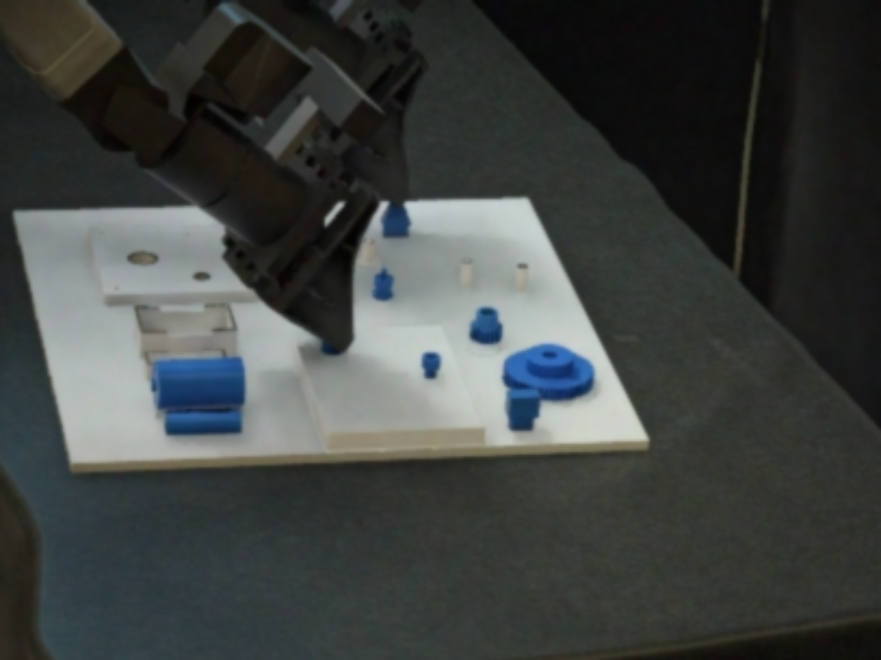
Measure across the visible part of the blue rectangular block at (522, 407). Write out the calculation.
Real size ~ 2.9 cm
Opposite edges: (522, 389), (522, 430)
Size in the image = 430 - 389 = 41 px
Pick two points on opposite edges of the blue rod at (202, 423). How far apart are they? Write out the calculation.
Real size ~ 5.0 cm
Opposite edges: (165, 423), (242, 423)
Size in the image = 242 - 165 = 77 px
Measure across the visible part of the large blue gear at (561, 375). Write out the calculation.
Real size ~ 6.4 cm
Opposite edges: (506, 357), (593, 386)
Size in the image = sqrt((593 - 506)**2 + (386 - 357)**2) = 92 px
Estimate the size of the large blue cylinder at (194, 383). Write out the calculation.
Real size ~ 6.4 cm
Opposite edges: (149, 385), (246, 381)
Size in the image = sqrt((246 - 149)**2 + (385 - 381)**2) = 97 px
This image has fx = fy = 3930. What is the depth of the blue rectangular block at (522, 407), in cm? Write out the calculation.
Distance from the camera = focal length * real size / size in the image = 3930 * 2.9 / 41 = 278.0 cm
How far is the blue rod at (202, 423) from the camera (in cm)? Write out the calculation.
Distance from the camera = focal length * real size / size in the image = 3930 * 5.0 / 77 = 255.2 cm
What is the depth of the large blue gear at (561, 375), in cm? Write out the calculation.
Distance from the camera = focal length * real size / size in the image = 3930 * 6.4 / 92 = 273.4 cm
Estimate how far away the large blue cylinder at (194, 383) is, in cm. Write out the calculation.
Distance from the camera = focal length * real size / size in the image = 3930 * 6.4 / 97 = 259.3 cm
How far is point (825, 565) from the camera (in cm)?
248.8
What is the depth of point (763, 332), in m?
2.778
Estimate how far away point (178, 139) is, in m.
2.519
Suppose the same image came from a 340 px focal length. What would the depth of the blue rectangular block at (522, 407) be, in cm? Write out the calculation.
Distance from the camera = focal length * real size / size in the image = 340 * 2.9 / 41 = 24.0 cm
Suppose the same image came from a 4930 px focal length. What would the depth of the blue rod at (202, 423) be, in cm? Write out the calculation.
Distance from the camera = focal length * real size / size in the image = 4930 * 5.0 / 77 = 320.1 cm
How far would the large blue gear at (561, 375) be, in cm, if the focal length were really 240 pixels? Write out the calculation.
Distance from the camera = focal length * real size / size in the image = 240 * 6.4 / 92 = 16.7 cm
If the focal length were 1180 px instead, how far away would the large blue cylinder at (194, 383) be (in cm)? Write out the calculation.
Distance from the camera = focal length * real size / size in the image = 1180 * 6.4 / 97 = 77.9 cm
